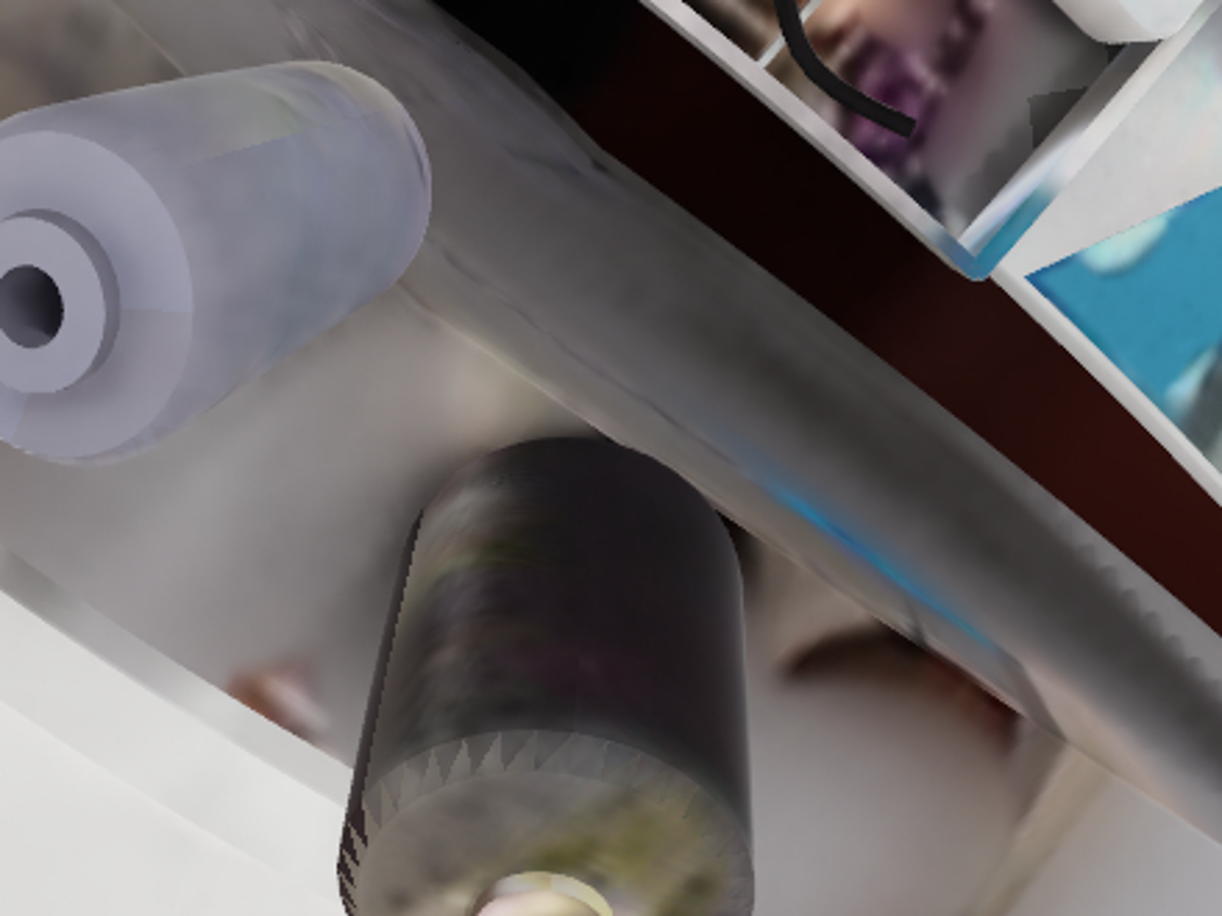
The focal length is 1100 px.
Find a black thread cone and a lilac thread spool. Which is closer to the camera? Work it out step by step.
Black thread cone: pixel (608, 839), depth ≈ 13.7 cm
Lilac thread spool: pixel (146, 212), depth ≈ 10.2 cm
Compare the depths: 10.2 < 13.7
Closer to the camera: lilac thread spool
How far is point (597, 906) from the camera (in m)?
0.138
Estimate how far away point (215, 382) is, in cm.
11.4
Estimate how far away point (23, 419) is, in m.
0.108
